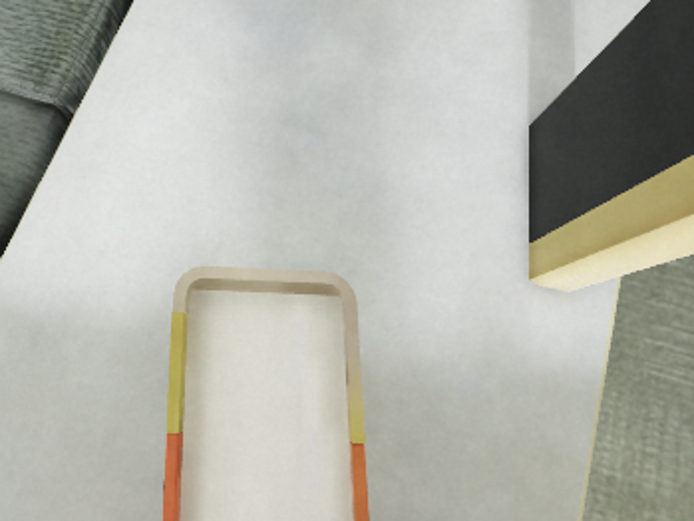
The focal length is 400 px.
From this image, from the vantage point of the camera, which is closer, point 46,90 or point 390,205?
point 390,205

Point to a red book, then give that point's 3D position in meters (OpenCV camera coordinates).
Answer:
(261, 454), at (-0.020, 0.042, 0.080)

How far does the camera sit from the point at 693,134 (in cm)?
26.6

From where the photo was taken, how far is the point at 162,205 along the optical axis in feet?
1.19

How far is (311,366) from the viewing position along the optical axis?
88 millimetres

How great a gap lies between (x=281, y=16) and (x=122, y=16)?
0.915 feet

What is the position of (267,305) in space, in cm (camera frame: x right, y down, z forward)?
(-2.0, 1.1, 9.0)

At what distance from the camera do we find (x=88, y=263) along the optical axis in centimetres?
33.4

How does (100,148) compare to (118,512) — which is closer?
(118,512)

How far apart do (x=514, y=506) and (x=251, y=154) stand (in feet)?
1.26

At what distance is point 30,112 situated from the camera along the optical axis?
1.446 ft

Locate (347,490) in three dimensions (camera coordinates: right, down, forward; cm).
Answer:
(-0.1, 4.9, 8.1)

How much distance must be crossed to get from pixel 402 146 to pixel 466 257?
12.6cm

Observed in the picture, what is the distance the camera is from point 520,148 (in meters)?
0.44

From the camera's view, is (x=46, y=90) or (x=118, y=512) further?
(x=46, y=90)

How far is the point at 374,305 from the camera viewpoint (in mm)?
366

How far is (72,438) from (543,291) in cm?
43.5

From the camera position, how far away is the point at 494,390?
0.36 m
